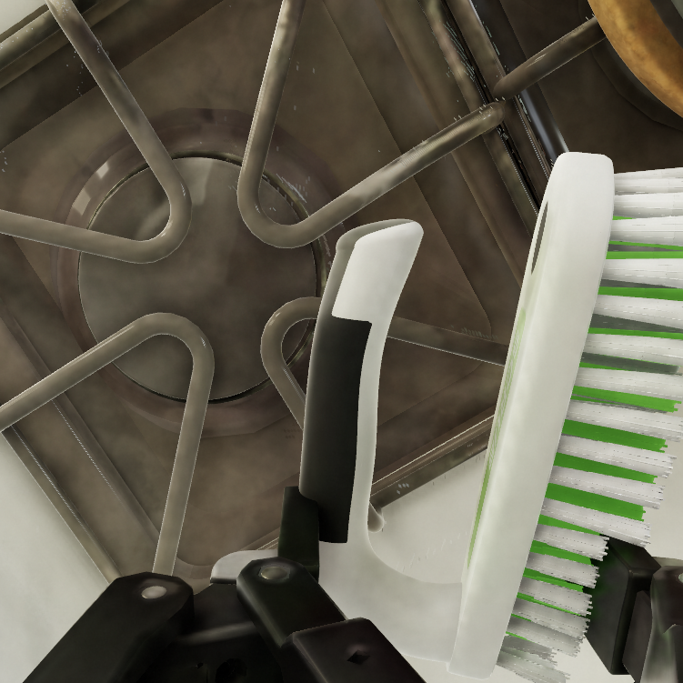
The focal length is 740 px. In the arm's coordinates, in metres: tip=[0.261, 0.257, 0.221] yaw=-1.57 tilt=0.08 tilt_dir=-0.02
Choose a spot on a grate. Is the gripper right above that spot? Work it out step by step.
Grate: at (64, 16)
Where the gripper would land: (365, 401)
Offset right in the picture ~ -0.102 m
Offset up in the picture ~ 0.128 m
Picture right, in the arm's axes = (cos(yaw), sin(yaw)) = (cos(-1.57), sin(-1.57)) = (0.001, -1.000)
Picture up, in the arm's axes = (-sin(yaw), cos(yaw)) = (1.000, 0.001)
Move = offset right * picture right + offset up * picture up = -0.102 * (0.001, -1.000) + 0.128 * (1.000, 0.001) = (0.128, 0.102) m
New position = tip + move = (0.261, 0.257) + (0.128, 0.102) = (0.389, 0.359) m
Distance to move = sqrt(0.128**2 + 0.102**2) = 0.164 m
Lined up (within 0.02 m)? 0.164 >= 0.02, so no
